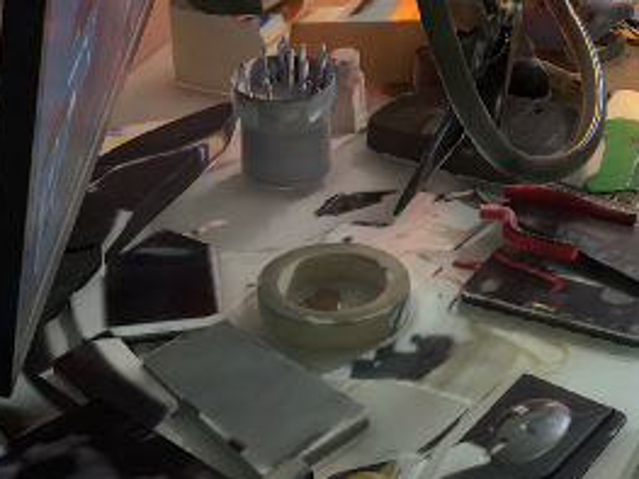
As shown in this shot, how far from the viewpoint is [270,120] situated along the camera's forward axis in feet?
5.207

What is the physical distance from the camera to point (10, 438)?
1.337m

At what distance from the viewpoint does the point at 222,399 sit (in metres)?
1.377

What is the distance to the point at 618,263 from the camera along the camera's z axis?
4.877ft

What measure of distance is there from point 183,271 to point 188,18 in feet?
0.982

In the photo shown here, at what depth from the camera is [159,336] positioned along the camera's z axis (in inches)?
57.19

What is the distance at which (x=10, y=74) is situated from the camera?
1.126m

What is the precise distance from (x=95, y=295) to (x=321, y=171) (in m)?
0.221

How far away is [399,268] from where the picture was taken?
1481 millimetres

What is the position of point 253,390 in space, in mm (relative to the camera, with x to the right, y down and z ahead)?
(-41, 95, 1385)

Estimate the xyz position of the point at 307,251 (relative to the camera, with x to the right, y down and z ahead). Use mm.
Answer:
(-8, 8, 1505)

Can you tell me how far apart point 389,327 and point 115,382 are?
18.4 centimetres

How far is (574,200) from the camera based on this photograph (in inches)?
60.60

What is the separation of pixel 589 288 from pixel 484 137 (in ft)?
0.572

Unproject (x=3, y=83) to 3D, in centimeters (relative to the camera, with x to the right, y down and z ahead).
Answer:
(-16.2, -8.0, 112.9)

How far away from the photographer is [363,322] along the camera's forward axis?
1430 mm
